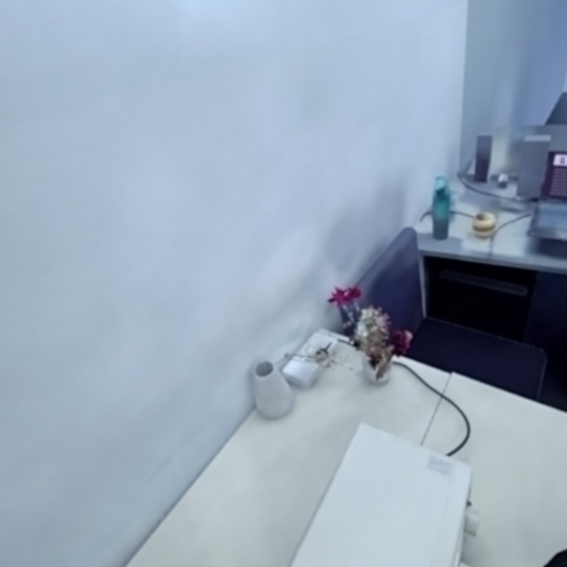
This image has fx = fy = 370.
[INFO] camera-to-colourful dried flower bouquet at (397, 343) distance: 68.5 cm
[INFO] point-to-point distance the colourful dried flower bouquet at (397, 343)–the white vase at (281, 404): 32.6 cm
[INFO] pixel (563, 221) → pixel (151, 406) length: 144.9 cm
[INFO] the white vase at (281, 404) camera distance: 86.8 cm
[INFO] depth at pixel (151, 406): 70.0 cm
[INFO] pixel (230, 139) depth from viewpoint: 68.3 cm
[INFO] nearest pick (pixel (406, 217), pixel (83, 359)): pixel (83, 359)
